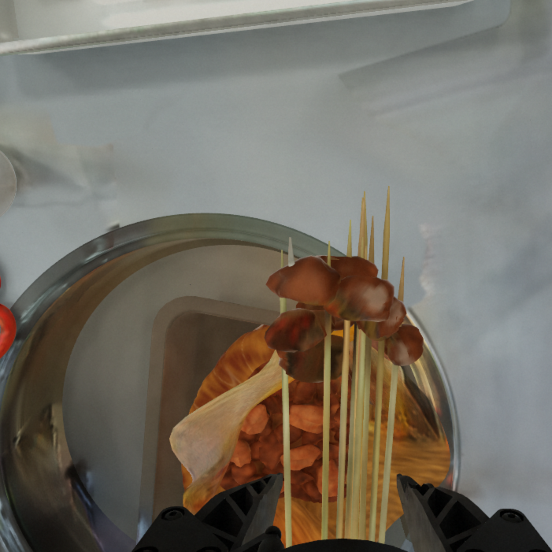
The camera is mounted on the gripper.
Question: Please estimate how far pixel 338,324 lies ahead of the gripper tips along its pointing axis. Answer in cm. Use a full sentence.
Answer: Counting only the direction the gripper points, pixel 338,324 is ahead of the jaw tips by 1.3 centimeters.

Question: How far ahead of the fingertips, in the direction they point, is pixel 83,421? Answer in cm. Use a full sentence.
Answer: Depth-wise, along the approach, pixel 83,421 lies in front of the fingers by 25.9 centimeters.

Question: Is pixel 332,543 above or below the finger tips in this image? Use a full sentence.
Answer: Pixel 332,543 appears below the finger tips in the image.

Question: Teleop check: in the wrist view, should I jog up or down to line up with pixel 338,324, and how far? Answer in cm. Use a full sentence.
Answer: To bring the jaws onto pixel 338,324 vertically in the wrist view, the gripper should travel 6.1 centimeters up.

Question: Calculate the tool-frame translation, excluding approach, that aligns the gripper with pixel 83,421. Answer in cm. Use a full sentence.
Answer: The alignment correction needed for pixel 83,421 in the gripper's own frame is 24.8 centimeters left and 6.1 centimeters down.

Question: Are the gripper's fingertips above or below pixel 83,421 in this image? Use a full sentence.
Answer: The gripper's fingertips appear below pixel 83,421 in the image.

